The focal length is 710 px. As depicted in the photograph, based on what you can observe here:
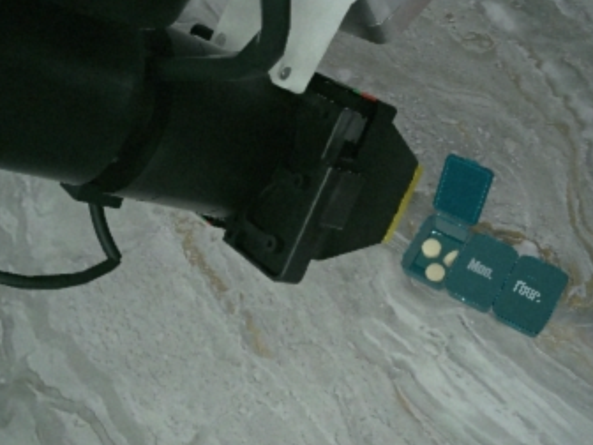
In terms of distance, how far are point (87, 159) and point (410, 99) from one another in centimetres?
32.0

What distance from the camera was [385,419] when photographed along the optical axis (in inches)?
15.56

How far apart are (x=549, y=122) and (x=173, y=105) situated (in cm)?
31.7

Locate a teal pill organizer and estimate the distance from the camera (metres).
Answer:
(528, 299), 0.382 metres

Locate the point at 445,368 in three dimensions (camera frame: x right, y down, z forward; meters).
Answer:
(0.085, 0.083, 0.400)

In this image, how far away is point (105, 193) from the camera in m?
0.221

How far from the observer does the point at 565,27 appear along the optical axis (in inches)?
18.76

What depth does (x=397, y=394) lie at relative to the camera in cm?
39.9

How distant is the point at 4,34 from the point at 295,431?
295 millimetres

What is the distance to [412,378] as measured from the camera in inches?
15.80

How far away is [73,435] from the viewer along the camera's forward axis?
16.91 inches

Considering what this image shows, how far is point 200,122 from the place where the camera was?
8.24 inches

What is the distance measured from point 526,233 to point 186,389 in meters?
0.225

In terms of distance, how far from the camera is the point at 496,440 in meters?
0.379

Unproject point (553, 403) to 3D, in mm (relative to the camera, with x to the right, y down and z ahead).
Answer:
(139, 98, 380)

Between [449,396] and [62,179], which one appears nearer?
[62,179]

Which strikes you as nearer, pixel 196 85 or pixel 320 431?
pixel 196 85

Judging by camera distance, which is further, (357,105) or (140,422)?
(140,422)
